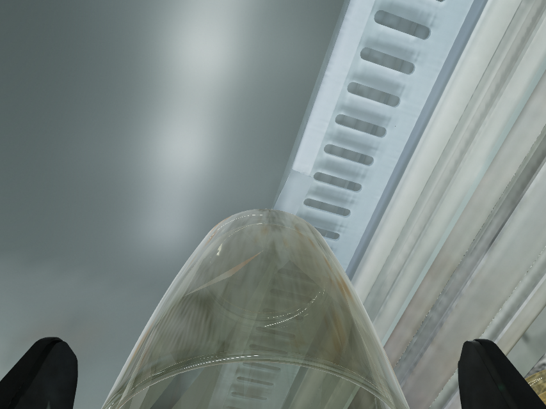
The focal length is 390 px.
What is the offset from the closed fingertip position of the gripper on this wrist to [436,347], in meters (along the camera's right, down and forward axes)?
(0.078, 0.024, 0.084)

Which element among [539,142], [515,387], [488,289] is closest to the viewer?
[515,387]

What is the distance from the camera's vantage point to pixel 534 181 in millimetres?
146

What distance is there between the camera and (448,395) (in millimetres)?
207

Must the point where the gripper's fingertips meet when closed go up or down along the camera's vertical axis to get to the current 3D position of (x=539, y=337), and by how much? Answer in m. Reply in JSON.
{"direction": "down", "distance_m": 0.022}

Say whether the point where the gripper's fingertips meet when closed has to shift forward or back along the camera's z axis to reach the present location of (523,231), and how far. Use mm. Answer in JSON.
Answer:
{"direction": "forward", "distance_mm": 56}

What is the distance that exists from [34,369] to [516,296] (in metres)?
0.189

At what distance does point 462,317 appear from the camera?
175mm

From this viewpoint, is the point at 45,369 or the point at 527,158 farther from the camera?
the point at 527,158

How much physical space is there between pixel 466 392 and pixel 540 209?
92 mm

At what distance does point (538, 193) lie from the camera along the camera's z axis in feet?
0.483

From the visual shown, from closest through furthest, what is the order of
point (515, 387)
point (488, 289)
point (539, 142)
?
point (515, 387)
point (539, 142)
point (488, 289)

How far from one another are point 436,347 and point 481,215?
71 millimetres

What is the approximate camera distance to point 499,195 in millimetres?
148

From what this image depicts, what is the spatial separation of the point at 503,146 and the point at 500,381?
0.296ft

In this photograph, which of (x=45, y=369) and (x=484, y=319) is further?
(x=484, y=319)

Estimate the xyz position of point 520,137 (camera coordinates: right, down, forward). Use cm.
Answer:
(8.9, -2.4, 13.8)

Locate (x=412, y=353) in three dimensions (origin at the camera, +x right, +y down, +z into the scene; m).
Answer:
(0.070, 0.075, 0.195)

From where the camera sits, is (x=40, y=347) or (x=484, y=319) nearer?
(x=40, y=347)

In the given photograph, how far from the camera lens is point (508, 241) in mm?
157

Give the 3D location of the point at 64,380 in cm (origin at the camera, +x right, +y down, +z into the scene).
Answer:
(-4.9, 4.1, 9.3)

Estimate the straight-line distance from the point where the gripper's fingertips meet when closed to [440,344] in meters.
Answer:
0.117

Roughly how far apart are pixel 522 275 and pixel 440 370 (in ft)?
0.203

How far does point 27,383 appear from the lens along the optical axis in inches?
3.16

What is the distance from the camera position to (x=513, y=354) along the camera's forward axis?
0.658ft

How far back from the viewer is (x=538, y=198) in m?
0.148

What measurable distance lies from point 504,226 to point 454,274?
3.3 cm
